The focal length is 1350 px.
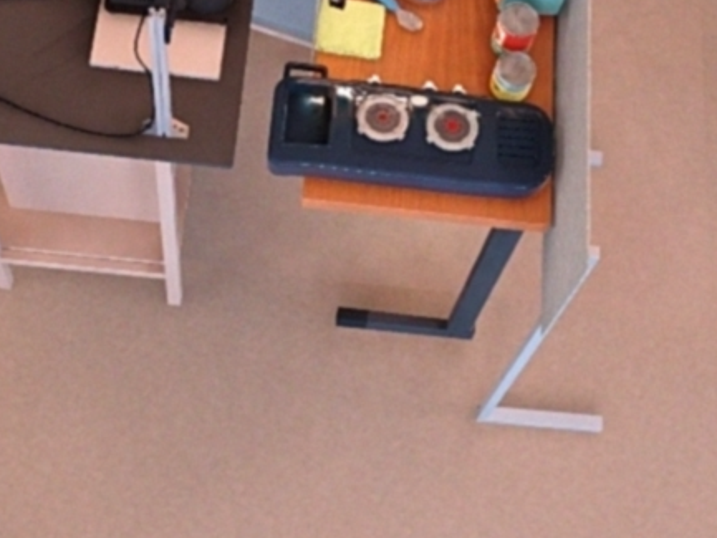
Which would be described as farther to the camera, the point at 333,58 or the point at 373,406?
the point at 373,406

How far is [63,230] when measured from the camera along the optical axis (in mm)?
2639

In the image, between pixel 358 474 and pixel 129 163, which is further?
pixel 358 474

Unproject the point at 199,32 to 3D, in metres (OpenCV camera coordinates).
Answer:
(-0.257, -0.384, 2.203)

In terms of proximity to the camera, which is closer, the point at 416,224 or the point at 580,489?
the point at 580,489

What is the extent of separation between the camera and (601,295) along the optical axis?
2.890m

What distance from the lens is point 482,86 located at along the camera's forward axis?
87.51 inches

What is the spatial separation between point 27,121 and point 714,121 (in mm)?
1640

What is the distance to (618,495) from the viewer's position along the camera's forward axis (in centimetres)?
273.4

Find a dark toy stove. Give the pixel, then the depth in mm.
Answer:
(454, 126), 2136 mm

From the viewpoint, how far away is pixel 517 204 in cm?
215.1

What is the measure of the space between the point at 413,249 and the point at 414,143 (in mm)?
776

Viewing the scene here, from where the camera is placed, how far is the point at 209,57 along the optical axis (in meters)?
2.188

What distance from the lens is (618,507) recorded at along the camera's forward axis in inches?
107.31

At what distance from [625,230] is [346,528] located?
0.894 metres

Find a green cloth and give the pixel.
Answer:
[336,28]

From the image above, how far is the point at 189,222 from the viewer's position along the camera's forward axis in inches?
112.59

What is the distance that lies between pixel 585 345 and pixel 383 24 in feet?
3.085

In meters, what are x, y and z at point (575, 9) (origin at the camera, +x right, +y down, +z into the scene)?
(0.350, -0.420, 2.155)
